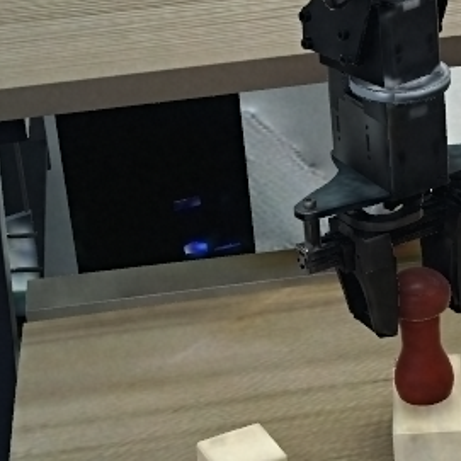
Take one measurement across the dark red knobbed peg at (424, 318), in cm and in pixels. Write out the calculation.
Real size ≈ 6.0 cm
Endpoints: (424, 267), (424, 406)
Apparent size = 406 − 267 = 139 px
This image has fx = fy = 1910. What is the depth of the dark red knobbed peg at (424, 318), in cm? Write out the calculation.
Distance from the camera = focal length × real size / apparent size = 1910 × 6.0 / 139 = 82.4 cm
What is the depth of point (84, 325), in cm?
93.8
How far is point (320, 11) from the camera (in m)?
0.740
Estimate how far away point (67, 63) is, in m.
0.894
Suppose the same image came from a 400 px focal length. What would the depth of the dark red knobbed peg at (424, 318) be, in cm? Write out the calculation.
Distance from the camera = focal length × real size / apparent size = 400 × 6.0 / 139 = 17.3 cm
